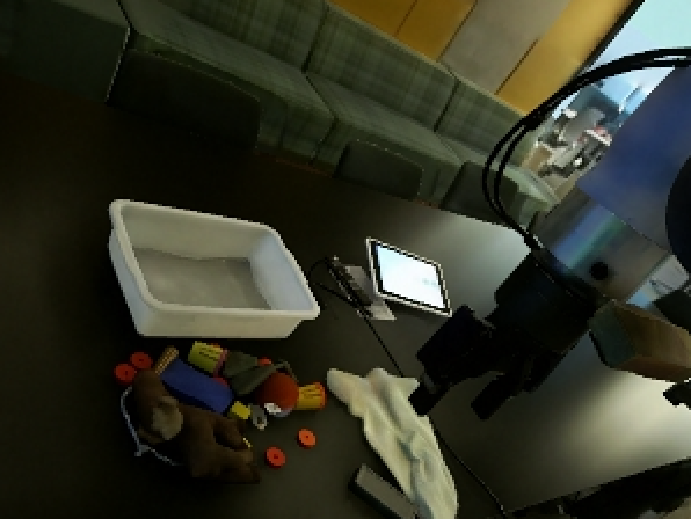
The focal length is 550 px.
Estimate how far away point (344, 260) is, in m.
1.509
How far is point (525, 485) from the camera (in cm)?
125.0
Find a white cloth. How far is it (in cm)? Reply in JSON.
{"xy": [434, 496], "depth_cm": 98.9}
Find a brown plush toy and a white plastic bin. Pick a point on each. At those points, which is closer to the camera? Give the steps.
Brown plush toy: pixel (223, 469), depth ≈ 79.8 cm
White plastic bin: pixel (161, 290), depth ≈ 102.7 cm
Depths: 79.8 < 102.7
Closer to the camera: brown plush toy
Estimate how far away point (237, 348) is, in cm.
104.0
